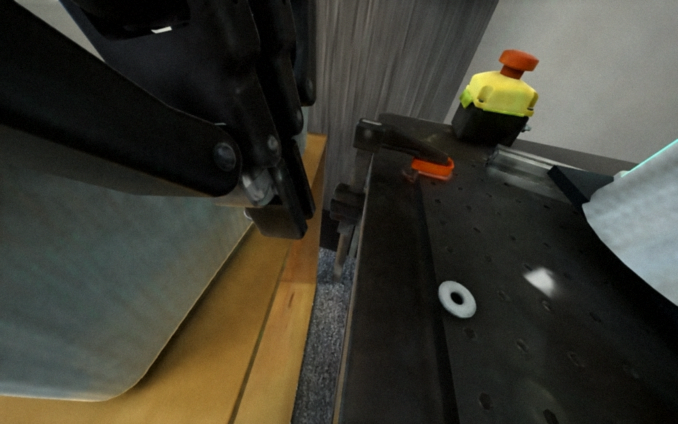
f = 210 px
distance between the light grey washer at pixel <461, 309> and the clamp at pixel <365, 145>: 6.1 inches
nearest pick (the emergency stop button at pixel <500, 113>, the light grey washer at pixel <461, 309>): the light grey washer
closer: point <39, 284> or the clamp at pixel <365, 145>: point <39, 284>
